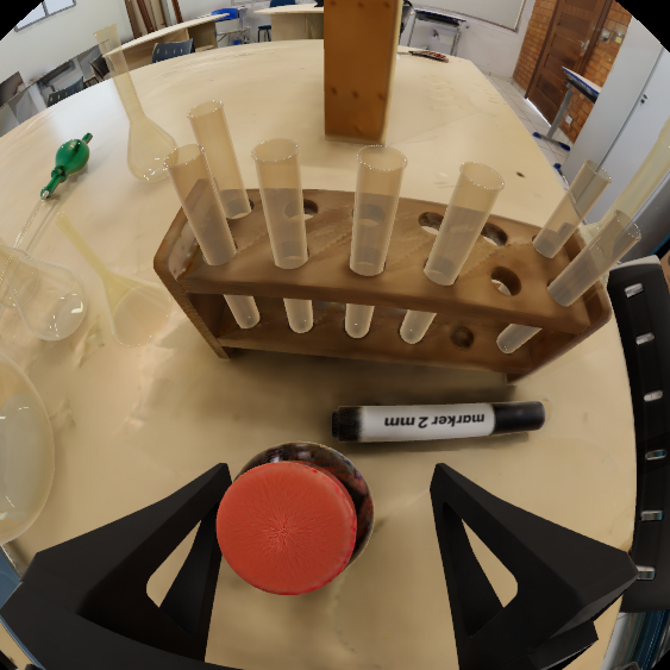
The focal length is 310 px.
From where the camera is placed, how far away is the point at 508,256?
11.2 cm

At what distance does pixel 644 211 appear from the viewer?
3.121 ft

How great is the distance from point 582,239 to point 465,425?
108mm

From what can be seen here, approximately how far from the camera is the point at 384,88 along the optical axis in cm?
21.8

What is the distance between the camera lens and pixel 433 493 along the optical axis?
101 millimetres

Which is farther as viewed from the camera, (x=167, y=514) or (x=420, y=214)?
(x=420, y=214)

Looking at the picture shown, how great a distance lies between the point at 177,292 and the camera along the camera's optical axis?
0.111 metres

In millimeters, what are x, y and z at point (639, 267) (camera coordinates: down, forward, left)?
(-94, 257, -390)

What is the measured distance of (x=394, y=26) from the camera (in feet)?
0.529

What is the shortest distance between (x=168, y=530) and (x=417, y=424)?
4.53 inches

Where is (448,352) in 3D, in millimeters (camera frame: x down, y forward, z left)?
(8, 147, -56)

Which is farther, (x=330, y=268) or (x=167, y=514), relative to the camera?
(x=330, y=268)

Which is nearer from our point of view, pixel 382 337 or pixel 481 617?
pixel 481 617

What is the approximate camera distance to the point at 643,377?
0.796ft

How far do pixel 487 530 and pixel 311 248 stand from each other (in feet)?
0.345

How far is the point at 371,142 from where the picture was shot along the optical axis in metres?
0.273

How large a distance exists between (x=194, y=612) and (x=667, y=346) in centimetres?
46.9

